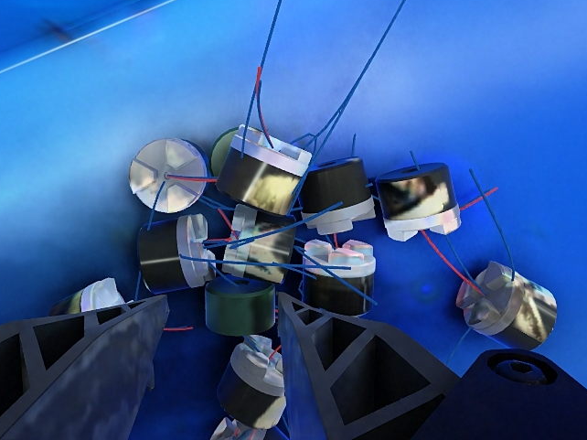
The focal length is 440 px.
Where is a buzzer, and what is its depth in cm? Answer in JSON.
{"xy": [250, 391], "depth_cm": 11.7}
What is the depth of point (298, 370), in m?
0.06
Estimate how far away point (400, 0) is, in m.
0.13
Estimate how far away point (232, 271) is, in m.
0.12
